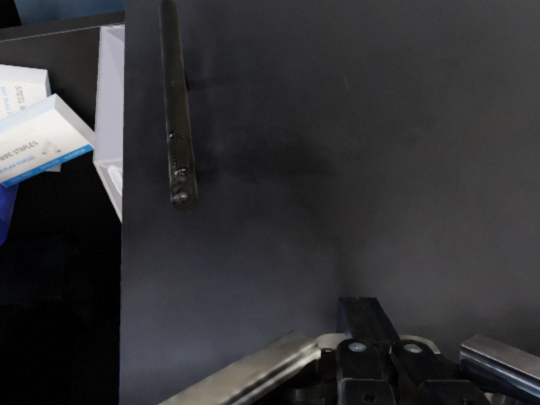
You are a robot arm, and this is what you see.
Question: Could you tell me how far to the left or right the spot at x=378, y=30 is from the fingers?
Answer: right 1.2 inches

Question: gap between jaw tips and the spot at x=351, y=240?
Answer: 1.9 inches

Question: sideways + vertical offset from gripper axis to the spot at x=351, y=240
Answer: right 0.1 inches / up 0.8 inches

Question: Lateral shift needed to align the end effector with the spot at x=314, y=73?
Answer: left 0.5 inches

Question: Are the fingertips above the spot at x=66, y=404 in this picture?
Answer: yes

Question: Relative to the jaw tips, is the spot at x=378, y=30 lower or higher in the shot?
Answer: higher

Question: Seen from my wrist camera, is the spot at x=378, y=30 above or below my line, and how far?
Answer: up 5.2 inches

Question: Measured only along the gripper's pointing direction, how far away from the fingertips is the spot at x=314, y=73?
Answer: 5.4 inches

